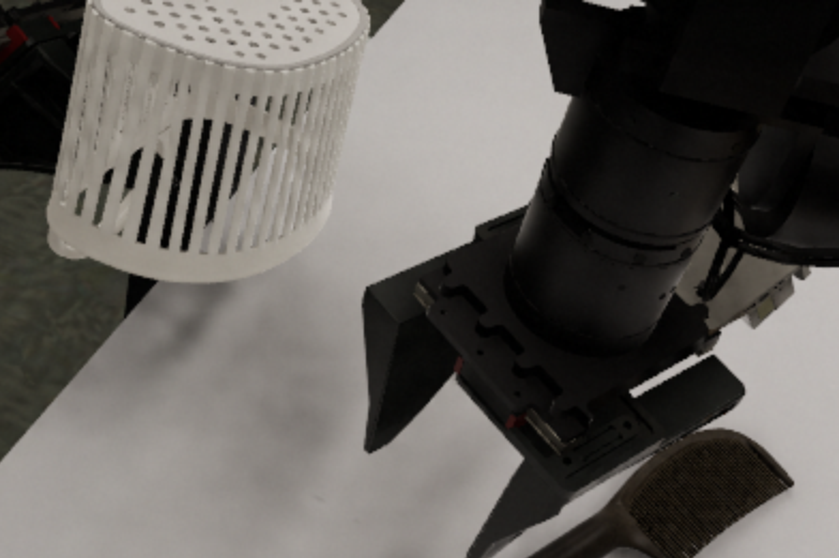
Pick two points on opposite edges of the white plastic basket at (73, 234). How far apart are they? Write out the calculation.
Actual span ≈ 11.1 cm
Opposite edges: (68, 104), (339, 155)
Apparent span = √((339 - 68)² + (155 - 104)²) = 276 px
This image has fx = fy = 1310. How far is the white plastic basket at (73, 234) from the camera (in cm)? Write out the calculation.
Depth = focal length × actual span / apparent span = 1310 × 11.1 / 276 = 52.7 cm
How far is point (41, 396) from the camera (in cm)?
131.5
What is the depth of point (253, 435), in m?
0.574
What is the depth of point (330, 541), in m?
0.551
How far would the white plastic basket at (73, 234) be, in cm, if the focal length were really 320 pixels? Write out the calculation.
Depth = focal length × actual span / apparent span = 320 × 11.1 / 276 = 12.9 cm
